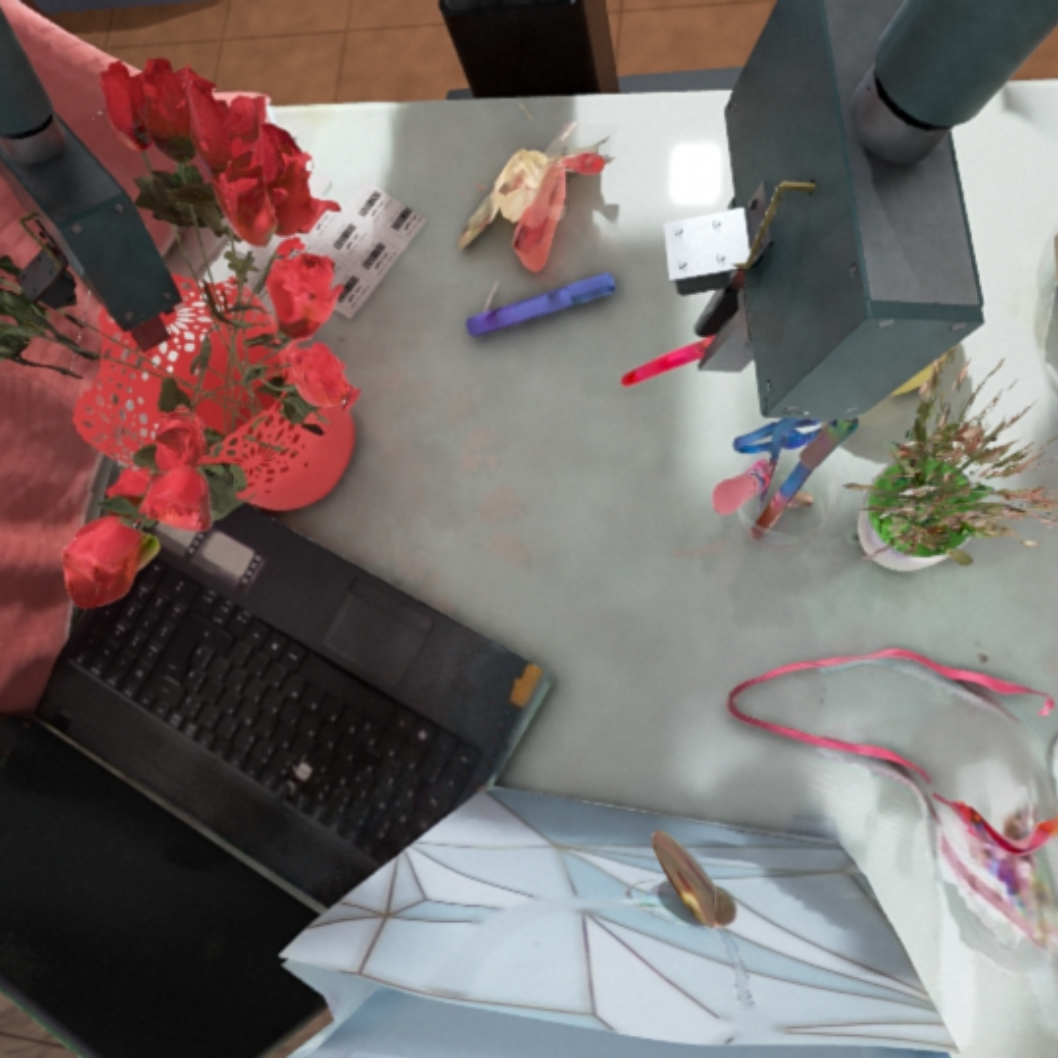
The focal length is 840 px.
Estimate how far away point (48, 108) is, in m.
0.480
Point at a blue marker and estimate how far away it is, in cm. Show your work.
Position in the image: (548, 301)
Edge pixels: (467, 328), (568, 296)
Apparent size = sqrt((568 - 467)^2 + (328 - 296)^2) = 106 px
Physical size ≈ 9.1 cm
Depth = focal length * physical size / apparent size = 840 * 9.1 / 106 = 72.1 cm
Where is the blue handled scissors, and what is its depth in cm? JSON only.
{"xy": [780, 428], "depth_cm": 55.5}
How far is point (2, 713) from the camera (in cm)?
69.1
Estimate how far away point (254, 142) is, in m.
0.536
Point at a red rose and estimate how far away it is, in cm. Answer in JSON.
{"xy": [244, 203], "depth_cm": 49.4}
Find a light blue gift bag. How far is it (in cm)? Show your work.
Position in the image: (597, 956)
Edge pixels: (314, 921), (938, 1009)
Apparent size = sqrt((938 - 314)^2 + (1009 - 921)^2) = 630 px
Physical size ≈ 26.3 cm
Depth = focal length * physical size / apparent size = 840 * 26.3 / 630 = 35.1 cm
